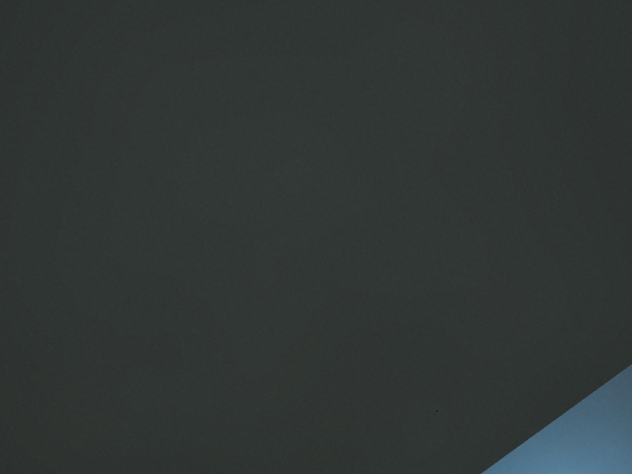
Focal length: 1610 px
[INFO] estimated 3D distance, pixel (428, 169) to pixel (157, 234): 0.22 m
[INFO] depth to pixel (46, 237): 1.27 m
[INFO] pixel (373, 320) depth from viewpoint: 1.31 m
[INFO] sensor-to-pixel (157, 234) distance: 1.27 m
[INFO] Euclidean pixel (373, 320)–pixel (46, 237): 0.27 m
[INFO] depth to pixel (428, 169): 1.27 m
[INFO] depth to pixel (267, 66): 1.23 m
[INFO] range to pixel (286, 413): 1.34 m
